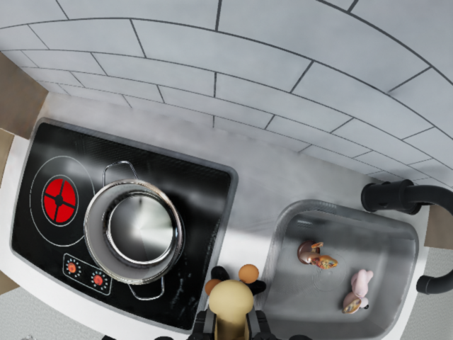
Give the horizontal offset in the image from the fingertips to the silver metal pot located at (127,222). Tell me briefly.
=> 106 mm to the left, more or less.
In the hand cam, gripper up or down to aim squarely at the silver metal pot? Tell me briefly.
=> Looks like up.
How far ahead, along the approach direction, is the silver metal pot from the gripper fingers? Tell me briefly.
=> 79 mm forward.
